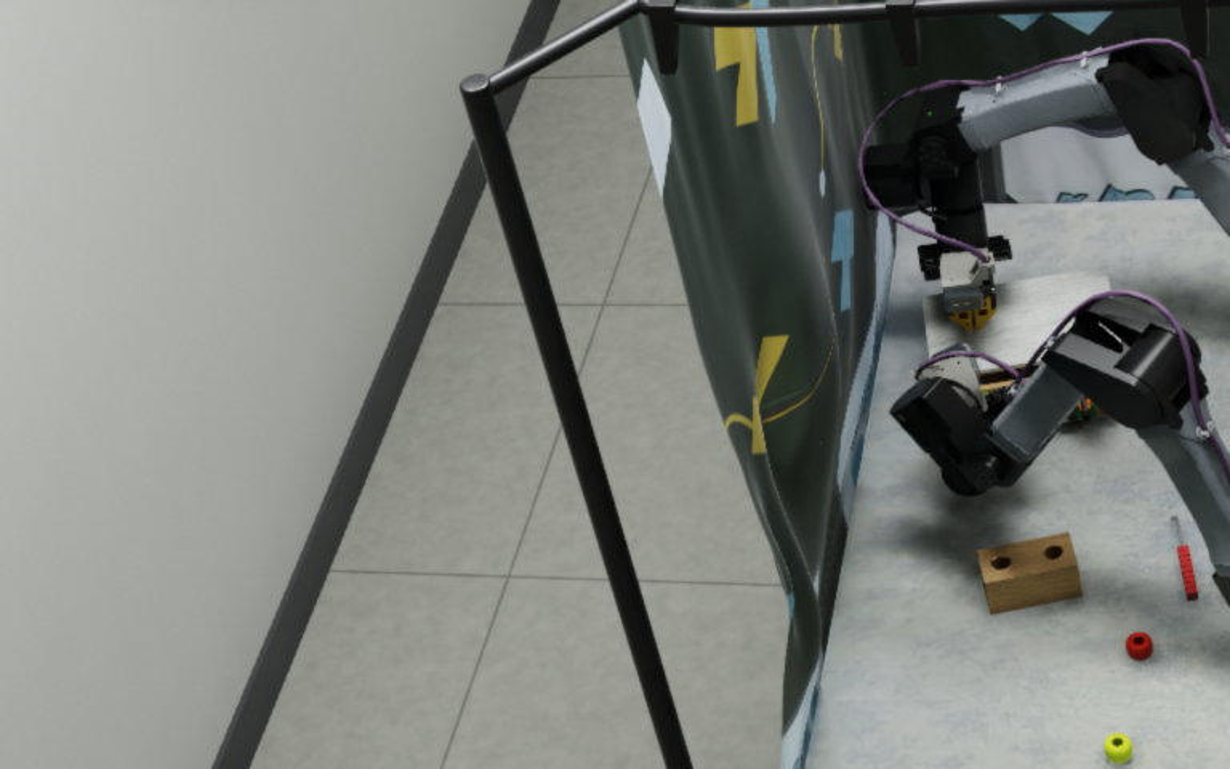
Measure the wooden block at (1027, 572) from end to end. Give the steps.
Actual size ≈ 10.1 cm
Opposite edges: (983, 582), (1077, 563)
Size in the image = √((1077 − 983)² + (582 − 563)²) = 96 px
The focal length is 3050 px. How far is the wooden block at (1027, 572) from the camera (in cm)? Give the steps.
Distance from the camera = focal length × actual size ÷ size in the image = 3050 × 10.1 ÷ 96 = 320.9 cm
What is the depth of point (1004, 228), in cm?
372.2
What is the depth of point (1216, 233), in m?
3.63
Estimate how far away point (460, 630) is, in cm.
446.2
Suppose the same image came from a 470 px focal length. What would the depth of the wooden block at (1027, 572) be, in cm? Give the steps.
Distance from the camera = focal length × actual size ÷ size in the image = 470 × 10.1 ÷ 96 = 49.4 cm
